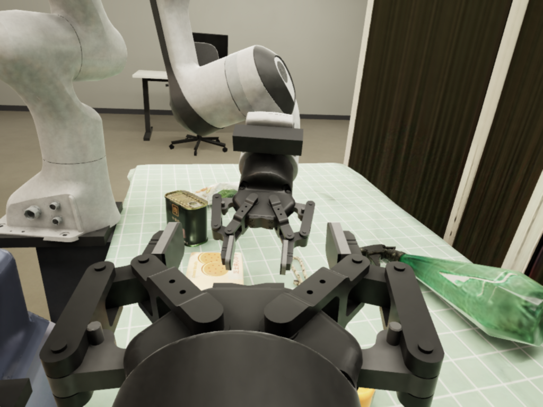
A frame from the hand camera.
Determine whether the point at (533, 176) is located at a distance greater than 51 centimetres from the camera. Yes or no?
Yes
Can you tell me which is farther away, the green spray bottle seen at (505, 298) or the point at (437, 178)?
point at (437, 178)
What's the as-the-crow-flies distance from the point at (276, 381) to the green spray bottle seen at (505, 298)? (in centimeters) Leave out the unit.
53.3
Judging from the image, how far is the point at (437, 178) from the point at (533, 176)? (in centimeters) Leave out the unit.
52.7
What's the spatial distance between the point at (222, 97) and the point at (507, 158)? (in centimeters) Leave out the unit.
87.3
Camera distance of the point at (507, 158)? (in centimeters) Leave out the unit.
101.4
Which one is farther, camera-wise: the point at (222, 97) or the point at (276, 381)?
point at (222, 97)
